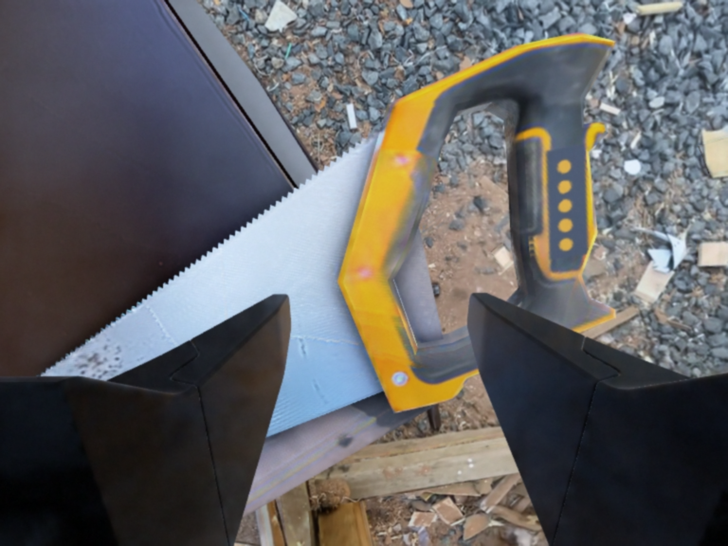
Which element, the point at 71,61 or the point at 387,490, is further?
the point at 387,490

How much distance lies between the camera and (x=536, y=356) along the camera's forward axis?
0.076 meters

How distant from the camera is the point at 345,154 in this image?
202mm

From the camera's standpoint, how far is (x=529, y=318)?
0.088 metres

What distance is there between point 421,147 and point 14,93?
0.211m

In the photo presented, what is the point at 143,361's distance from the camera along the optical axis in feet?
0.744

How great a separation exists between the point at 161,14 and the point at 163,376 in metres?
0.216

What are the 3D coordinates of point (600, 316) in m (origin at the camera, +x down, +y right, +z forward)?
(0.021, 0.115, 0.200)

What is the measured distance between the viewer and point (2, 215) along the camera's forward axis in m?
0.224

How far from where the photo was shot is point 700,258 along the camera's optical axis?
813 millimetres

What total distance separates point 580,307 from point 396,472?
0.630 metres

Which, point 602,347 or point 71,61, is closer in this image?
point 602,347

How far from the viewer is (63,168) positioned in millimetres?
219

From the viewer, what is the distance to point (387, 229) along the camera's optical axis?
0.198m

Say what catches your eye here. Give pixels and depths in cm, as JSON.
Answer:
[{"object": "hand saw", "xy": [344, 336], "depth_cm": 21.9}, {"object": "light wooden plank", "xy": [494, 454], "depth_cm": 74.0}, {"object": "pale offcut", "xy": [705, 255], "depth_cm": 81.3}]

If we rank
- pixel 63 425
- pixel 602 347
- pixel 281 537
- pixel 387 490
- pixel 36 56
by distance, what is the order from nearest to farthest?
pixel 63 425, pixel 602 347, pixel 36 56, pixel 281 537, pixel 387 490

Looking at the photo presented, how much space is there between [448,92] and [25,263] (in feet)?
0.793

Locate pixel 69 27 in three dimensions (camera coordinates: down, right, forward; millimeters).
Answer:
(-124, -148, 208)
